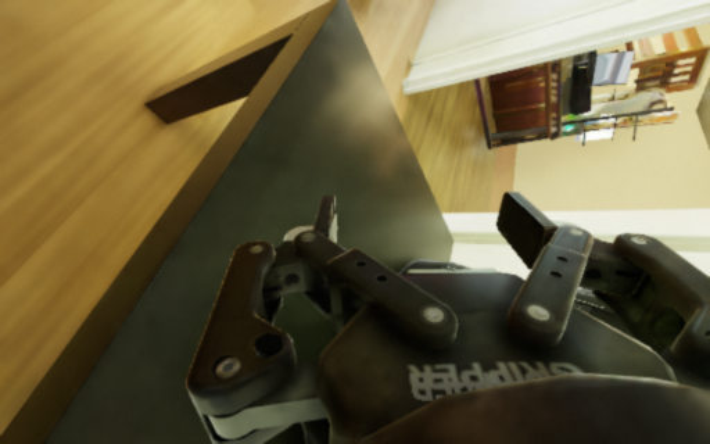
1. From the spot at pixel 400,336, how far is the spot at pixel 114,157?
[a] 33.1 centimetres
[b] 9.0 centimetres
[c] 17.2 centimetres
[d] 63.7 centimetres
d
2. Estimate the distance from the camera to the spot at pixel 147,407.
[a] 7.8 centimetres
[b] 17.4 centimetres
[c] 11.6 centimetres
b
3. How far is the spot at pixel 370,11 to the spot at pixel 147,407?
[a] 215.5 centimetres
[b] 147.5 centimetres
b
4. Is the spot at pixel 114,157 more distant from the camera than 90 centimetres?
[a] No
[b] Yes
a
5. Measure the spot at pixel 426,115 to the spot at pixel 685,13, straight line.
[a] 105.8 centimetres
[b] 199.7 centimetres
[c] 56.1 centimetres
[d] 29.7 centimetres
a
6. As seen in the photo, which lies farther from the camera: the spot at pixel 243,411 or the spot at pixel 426,115?
[a] the spot at pixel 243,411
[b] the spot at pixel 426,115
b
7. quick q: the spot at pixel 685,13 under 60 centimetres from the cam?
[a] No
[b] Yes
a
8. what depth is the spot at pixel 370,11 at
[a] 125.2 centimetres
[b] 62.4 centimetres
[c] 31.1 centimetres
a
